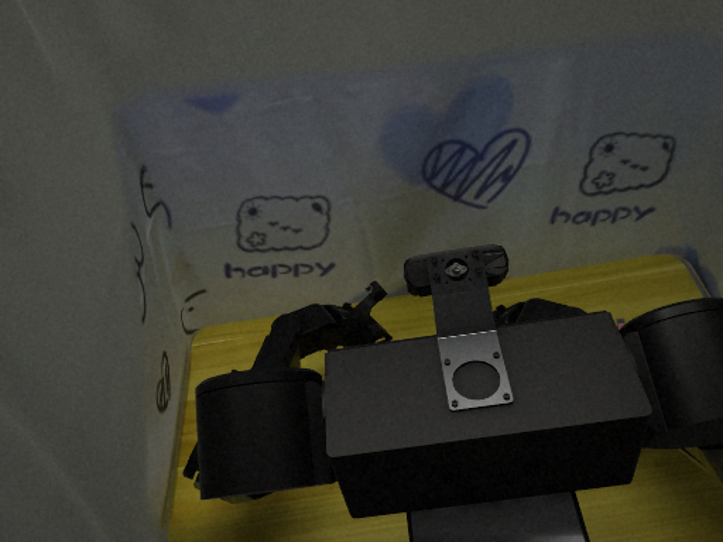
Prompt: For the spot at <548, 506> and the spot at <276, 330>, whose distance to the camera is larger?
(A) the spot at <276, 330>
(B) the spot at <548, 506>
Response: (A)

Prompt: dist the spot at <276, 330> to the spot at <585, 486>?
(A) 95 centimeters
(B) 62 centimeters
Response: (B)

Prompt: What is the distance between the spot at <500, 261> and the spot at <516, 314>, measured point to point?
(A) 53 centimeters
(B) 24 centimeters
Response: (A)

